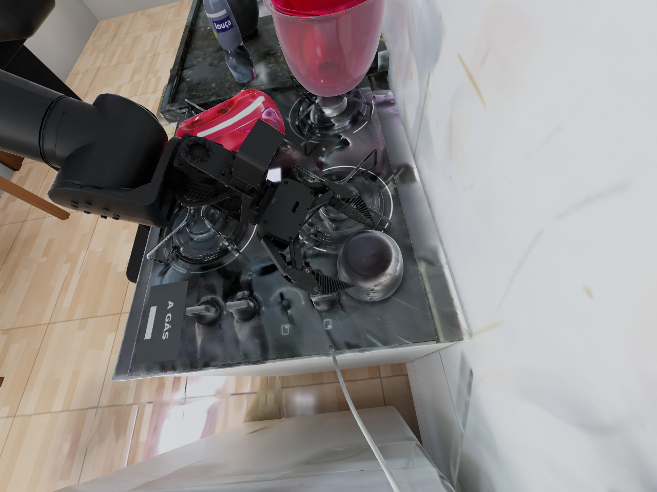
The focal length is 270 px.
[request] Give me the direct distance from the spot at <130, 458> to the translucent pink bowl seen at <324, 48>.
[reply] approximately 1.725 m
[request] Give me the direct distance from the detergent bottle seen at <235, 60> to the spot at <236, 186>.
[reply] approximately 0.552 m
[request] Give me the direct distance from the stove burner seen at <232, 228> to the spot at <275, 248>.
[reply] approximately 0.206 m
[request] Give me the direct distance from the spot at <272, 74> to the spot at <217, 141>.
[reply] approximately 0.385 m
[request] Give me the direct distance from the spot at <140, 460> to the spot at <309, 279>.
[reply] approximately 1.491 m
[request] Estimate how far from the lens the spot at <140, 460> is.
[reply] approximately 1.191 m
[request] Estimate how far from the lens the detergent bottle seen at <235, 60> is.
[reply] approximately 0.657 m
